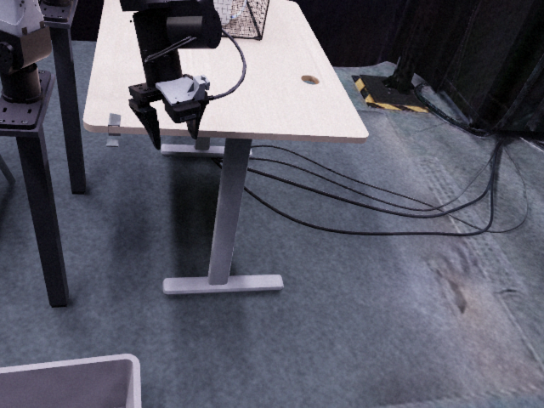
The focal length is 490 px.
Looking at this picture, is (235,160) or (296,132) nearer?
(296,132)

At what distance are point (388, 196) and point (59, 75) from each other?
1.244 metres

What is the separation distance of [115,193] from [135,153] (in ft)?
0.787

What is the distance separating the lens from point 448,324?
151.3 cm

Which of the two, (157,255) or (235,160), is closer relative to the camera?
(235,160)

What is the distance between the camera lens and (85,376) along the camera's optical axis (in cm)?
106.8

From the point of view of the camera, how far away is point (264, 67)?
1.251 metres

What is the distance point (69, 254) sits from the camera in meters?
1.475

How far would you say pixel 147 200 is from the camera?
1703 millimetres

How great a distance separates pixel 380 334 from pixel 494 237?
0.734m

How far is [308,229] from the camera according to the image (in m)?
1.730

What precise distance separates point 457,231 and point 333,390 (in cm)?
88.4

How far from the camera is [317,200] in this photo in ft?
6.097

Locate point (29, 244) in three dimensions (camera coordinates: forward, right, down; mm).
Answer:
(1479, -717, 119)

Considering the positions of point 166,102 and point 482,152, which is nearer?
point 166,102

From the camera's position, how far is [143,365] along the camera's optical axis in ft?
4.105

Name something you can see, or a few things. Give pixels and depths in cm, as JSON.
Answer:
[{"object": "black wire mesh basket", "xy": [233, 36], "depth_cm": 134.0}]

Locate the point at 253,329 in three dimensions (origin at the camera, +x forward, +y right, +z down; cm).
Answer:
(138.4, -5.1, 35.3)
